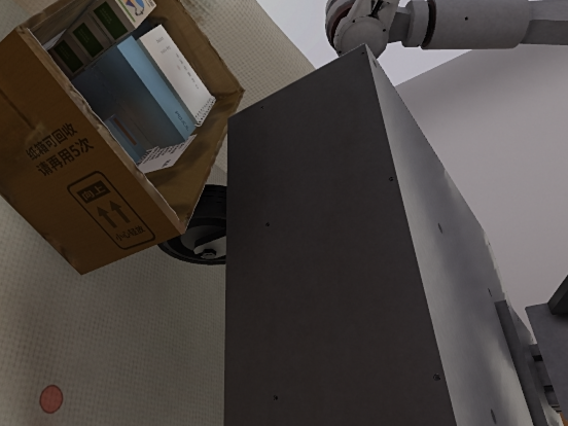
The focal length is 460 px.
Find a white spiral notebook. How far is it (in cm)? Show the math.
Location: (181, 87)
Opposite edges: (149, 32), (207, 115)
Apparent size = √((207 − 149)² + (115 − 32)²) = 101 px
Real size ≈ 13.8 cm
Depth = focal length × real size / apparent size = 460 × 13.8 / 101 = 62.9 cm
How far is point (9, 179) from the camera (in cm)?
52.1
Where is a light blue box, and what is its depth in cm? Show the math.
Location: (157, 120)
Opposite edges: (113, 49), (183, 142)
Apparent size = √((183 − 113)² + (142 − 49)²) = 116 px
Real size ≈ 14.7 cm
Depth = focal length × real size / apparent size = 460 × 14.7 / 116 = 58.3 cm
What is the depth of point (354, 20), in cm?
56.2
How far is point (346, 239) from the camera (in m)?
0.412
